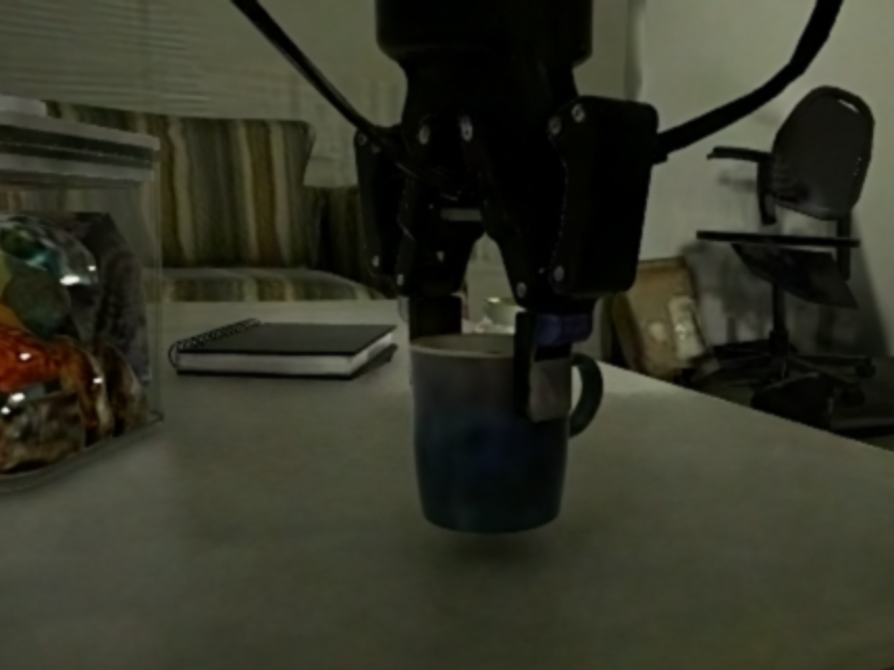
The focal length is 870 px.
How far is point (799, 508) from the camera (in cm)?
40.0
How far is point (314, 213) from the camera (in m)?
2.091
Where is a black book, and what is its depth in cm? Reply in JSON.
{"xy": [285, 342], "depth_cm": 70.1}
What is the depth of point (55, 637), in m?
0.258
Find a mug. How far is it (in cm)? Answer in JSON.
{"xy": [481, 494], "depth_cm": 30.9}
